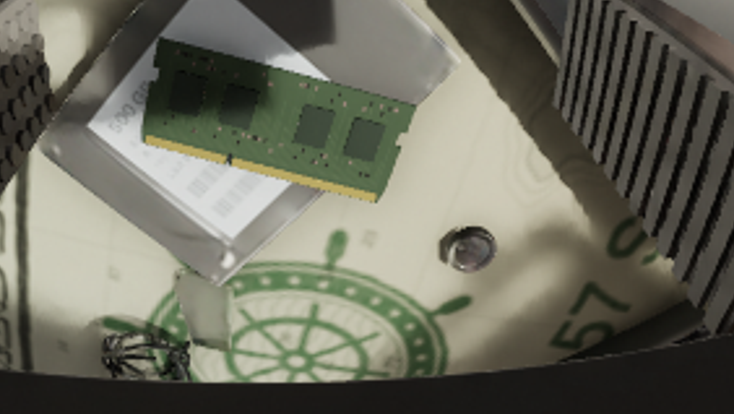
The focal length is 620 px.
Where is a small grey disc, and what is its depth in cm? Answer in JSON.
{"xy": [475, 253], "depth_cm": 18.4}
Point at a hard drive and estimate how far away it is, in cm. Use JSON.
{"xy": [318, 16], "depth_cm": 14.9}
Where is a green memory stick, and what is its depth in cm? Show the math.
Position in the image: (324, 134)
Opposite edges: (148, 89), (398, 154)
Span in the image = √((398 − 148)² + (154 − 89)²) = 258 px
True span ≈ 6.7 cm
Depth = focal length × true span ÷ span in the image = 620 × 6.7 ÷ 258 = 16.1 cm
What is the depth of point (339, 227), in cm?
18.6
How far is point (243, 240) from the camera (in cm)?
17.7
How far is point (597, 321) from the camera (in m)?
0.201
